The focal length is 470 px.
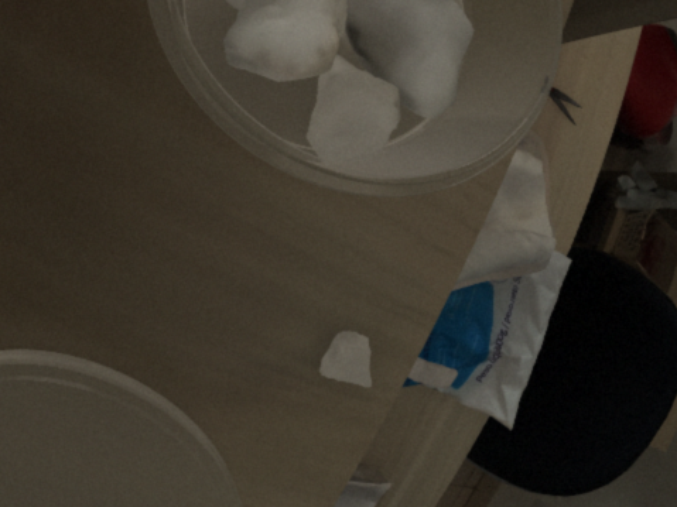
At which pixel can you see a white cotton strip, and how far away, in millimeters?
(447,377), 497 millimeters

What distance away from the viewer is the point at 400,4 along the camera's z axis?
0.488 ft

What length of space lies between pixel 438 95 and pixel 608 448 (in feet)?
2.053

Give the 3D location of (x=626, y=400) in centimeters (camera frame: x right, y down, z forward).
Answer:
(42.9, 22.7, 58.5)

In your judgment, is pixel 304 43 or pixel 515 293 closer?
pixel 304 43

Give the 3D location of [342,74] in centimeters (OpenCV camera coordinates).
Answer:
(0.1, -6.3, 15.6)

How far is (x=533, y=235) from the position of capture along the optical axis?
492mm

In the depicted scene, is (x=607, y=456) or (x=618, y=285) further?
(x=618, y=285)

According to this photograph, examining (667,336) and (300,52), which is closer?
(300,52)

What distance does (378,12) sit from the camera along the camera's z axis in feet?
0.493

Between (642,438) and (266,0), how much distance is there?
70.8cm

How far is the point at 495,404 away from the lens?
53.9cm

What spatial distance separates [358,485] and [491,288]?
0.897 feet

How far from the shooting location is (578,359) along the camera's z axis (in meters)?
0.666

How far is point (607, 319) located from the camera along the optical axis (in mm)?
670

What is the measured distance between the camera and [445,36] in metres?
0.156

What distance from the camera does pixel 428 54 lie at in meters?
0.159

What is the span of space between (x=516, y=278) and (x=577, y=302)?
9.78 inches
